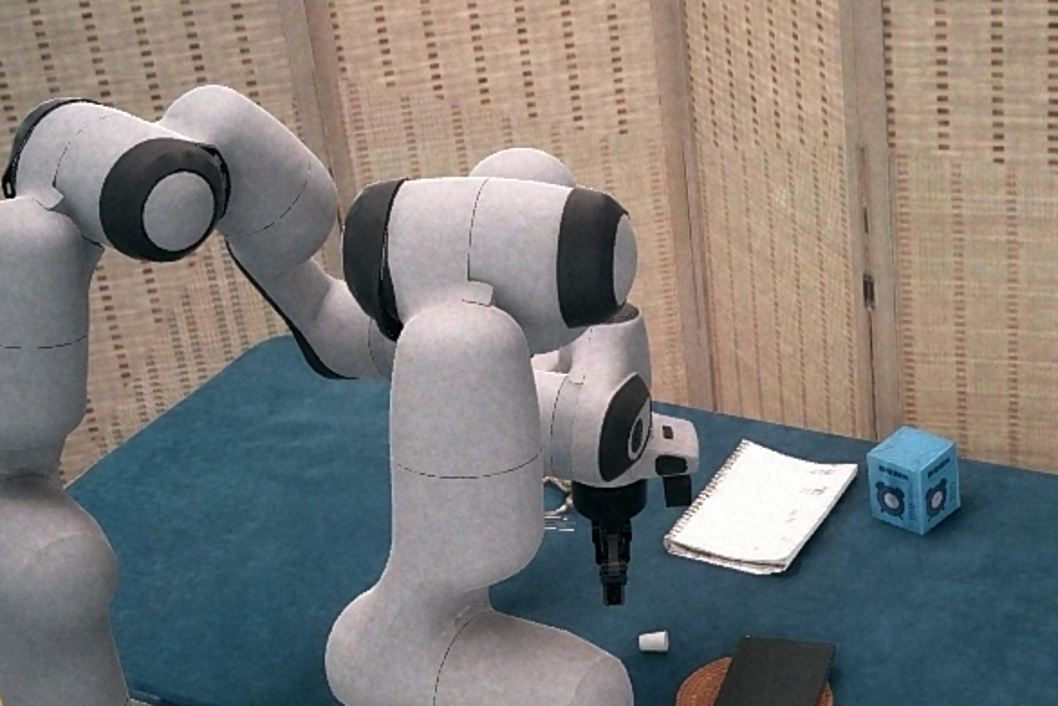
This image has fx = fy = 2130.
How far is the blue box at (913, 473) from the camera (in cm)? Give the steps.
Actual size: about 11.7 cm
Endpoints: (910, 427), (917, 532)
Size in the image = sqrt((917 - 910)^2 + (532 - 427)^2) = 105 px
Distance from the camera = focal length * actual size / size in the image = 2130 * 11.7 / 105 = 237.3 cm
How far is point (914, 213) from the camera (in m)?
2.52
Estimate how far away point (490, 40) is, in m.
2.84
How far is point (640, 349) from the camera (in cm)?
196.0
